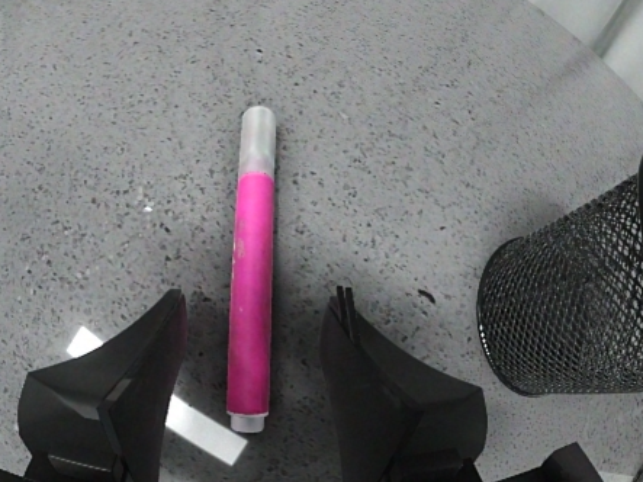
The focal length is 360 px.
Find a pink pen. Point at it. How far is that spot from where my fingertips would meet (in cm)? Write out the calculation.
Where the fingertips would meet: at (254, 311), depth: about 12.5 cm
Pink pen: at (243, 379), depth: about 11.7 cm
Ahead = object depth - fingertip depth = 11.7 - 12.5 = -0.8 cm
Right of the fingertips: about -0.4 cm
Down from the fingertips: about 2.3 cm
Distance = sqrt(ahead^2 + right^2 + down^2) = sqrt((-0.8)^2 + (-0.4)^2 + 2.3^2) = 2.5 cm
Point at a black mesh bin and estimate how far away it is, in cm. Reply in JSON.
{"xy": [523, 293], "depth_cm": 11.8}
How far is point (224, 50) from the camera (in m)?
0.184
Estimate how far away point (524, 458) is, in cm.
12.4
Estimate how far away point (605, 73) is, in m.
0.242
